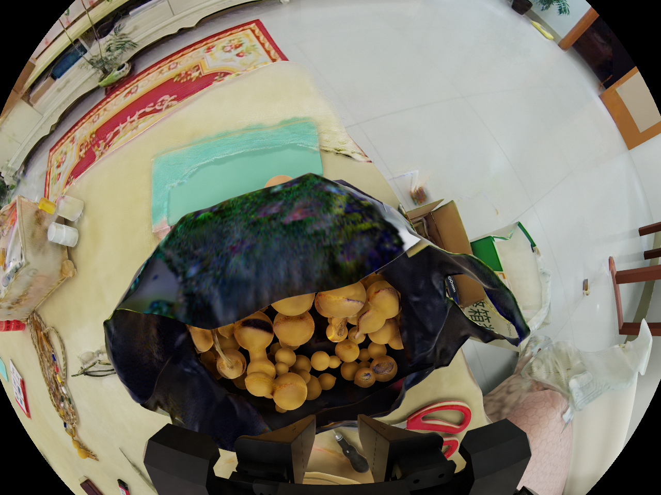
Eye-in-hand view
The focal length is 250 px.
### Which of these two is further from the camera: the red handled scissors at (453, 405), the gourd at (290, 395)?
the red handled scissors

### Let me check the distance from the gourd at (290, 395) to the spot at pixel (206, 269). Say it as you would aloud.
five inches

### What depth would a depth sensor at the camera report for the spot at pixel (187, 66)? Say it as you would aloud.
thirty-three inches

